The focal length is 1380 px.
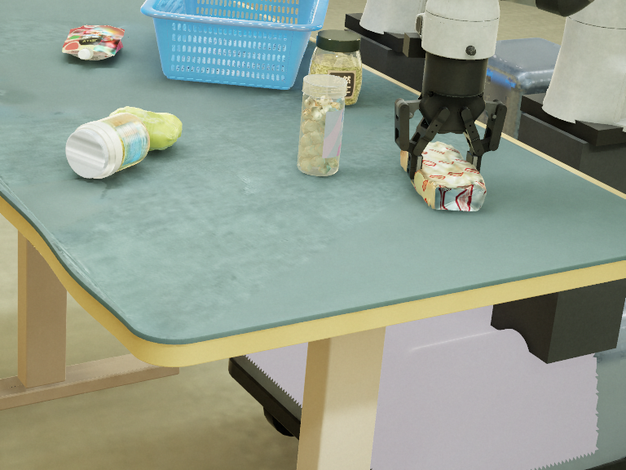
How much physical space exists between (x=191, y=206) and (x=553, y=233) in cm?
42.3

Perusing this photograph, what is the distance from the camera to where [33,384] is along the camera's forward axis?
262.6 cm

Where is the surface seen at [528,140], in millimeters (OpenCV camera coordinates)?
(320, -140, 2056)

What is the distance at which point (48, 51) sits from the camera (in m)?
2.154

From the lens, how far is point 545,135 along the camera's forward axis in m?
2.021

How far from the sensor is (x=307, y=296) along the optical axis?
140.3 centimetres

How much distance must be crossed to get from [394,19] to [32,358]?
3.048ft

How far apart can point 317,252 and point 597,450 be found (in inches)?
37.30

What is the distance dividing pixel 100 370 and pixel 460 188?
4.128 feet

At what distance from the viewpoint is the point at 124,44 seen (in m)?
2.230

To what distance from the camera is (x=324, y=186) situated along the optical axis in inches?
67.00

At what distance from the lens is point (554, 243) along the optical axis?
159.1 cm

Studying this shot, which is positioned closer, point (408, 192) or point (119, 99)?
point (408, 192)

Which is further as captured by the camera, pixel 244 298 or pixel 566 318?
pixel 566 318

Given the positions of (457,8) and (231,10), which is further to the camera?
(231,10)

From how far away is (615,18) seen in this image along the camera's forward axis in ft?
6.322

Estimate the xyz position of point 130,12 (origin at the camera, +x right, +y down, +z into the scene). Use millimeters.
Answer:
(-321, -389, 2426)
